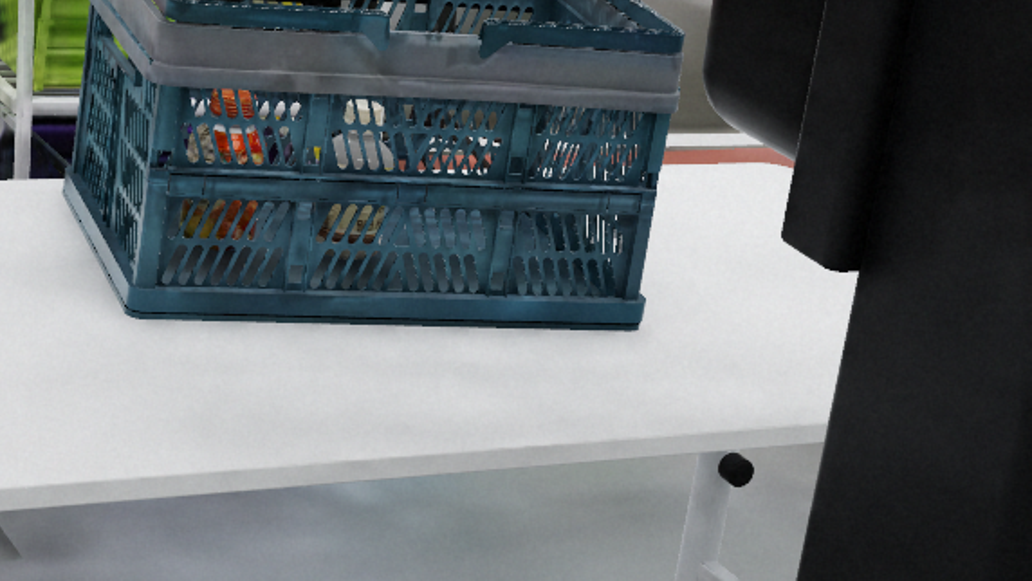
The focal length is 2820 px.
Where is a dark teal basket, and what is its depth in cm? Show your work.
Position in the image: (531, 242)
Edge pixels: (77, 111), (663, 153)
Size in pixels = sqrt((663 - 77)^2 + (153 - 111)^2) = 588 px
Actual size: about 50.0 cm
Distance from the camera = focal length * actual size / size in pixels = 2820 * 50.0 / 588 = 239.8 cm
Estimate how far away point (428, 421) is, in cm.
208.5
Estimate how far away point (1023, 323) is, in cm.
147.8
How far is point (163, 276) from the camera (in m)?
2.276
